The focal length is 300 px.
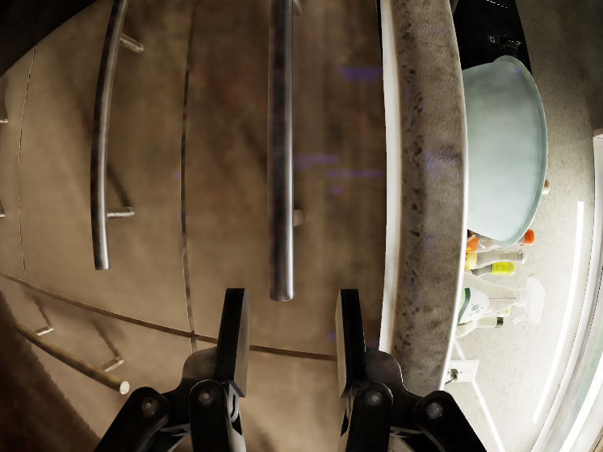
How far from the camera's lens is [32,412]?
0.337 meters

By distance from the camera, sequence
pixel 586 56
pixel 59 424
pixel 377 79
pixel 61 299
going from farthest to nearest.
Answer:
pixel 586 56 → pixel 59 424 → pixel 61 299 → pixel 377 79

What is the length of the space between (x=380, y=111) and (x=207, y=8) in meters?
0.148

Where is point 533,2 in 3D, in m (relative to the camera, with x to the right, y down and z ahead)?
(0.671, -0.646, 0.528)

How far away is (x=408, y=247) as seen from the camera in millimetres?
124

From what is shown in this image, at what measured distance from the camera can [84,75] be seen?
211 millimetres

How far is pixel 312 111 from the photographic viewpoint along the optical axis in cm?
16.4

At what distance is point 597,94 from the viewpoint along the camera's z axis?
511 mm

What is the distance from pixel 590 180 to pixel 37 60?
1153mm

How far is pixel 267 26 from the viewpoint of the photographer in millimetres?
165

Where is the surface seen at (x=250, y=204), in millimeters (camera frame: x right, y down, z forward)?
(-30, -13, 179)

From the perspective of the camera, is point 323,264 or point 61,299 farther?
point 61,299

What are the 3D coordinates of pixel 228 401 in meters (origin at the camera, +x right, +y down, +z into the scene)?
(-0.022, 0.054, 0.082)

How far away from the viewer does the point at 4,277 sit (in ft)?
0.957

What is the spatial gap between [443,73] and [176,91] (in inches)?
6.64

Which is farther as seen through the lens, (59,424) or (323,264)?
(59,424)

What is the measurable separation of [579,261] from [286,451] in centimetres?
85.9

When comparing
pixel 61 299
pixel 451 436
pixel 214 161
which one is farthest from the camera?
pixel 61 299

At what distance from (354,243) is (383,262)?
0.75 inches

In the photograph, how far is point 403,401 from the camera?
81mm

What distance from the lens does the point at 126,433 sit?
6.5 cm

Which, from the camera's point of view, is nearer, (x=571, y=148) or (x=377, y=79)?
(x=377, y=79)

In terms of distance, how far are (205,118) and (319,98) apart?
0.074 m
